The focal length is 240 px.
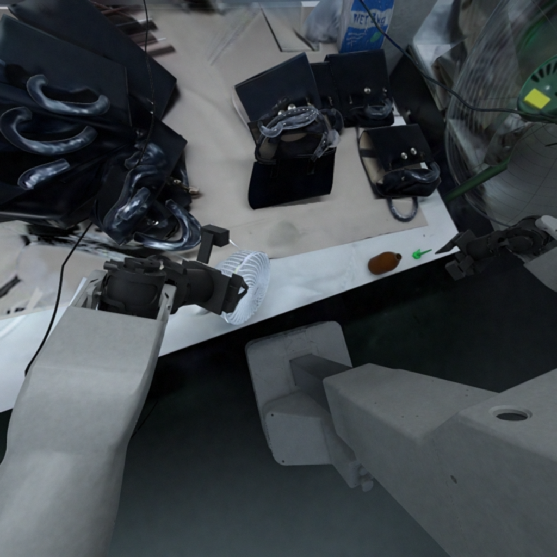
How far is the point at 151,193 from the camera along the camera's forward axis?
23.80 inches

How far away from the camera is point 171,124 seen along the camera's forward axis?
765 mm

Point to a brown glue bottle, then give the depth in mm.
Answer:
(377,262), 748 mm

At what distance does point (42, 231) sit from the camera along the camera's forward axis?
63.8cm

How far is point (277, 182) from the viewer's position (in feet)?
2.329

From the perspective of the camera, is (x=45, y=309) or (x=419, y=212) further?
(x=419, y=212)

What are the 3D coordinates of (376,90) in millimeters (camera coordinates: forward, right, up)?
(900, 361, 693)

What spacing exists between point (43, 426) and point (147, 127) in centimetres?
71.5

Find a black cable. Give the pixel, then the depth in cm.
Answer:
[403, 50], 64.6 cm

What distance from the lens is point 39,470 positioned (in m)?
0.181

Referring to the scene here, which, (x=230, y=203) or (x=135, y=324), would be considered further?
(x=230, y=203)

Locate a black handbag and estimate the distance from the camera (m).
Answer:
(395,149), 0.853 m

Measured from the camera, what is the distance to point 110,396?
8.42 inches

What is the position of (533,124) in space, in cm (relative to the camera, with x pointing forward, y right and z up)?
(65.8, 68.6, 41.4)

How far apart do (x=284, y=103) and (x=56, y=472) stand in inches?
35.93

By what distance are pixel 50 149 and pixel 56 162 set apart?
3.1 centimetres

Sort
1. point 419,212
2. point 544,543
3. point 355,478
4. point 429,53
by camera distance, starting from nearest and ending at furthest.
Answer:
point 544,543, point 355,478, point 419,212, point 429,53

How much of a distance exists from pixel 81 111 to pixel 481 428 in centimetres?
87.2

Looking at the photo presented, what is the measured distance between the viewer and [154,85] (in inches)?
29.54

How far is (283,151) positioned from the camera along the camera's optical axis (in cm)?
65.2
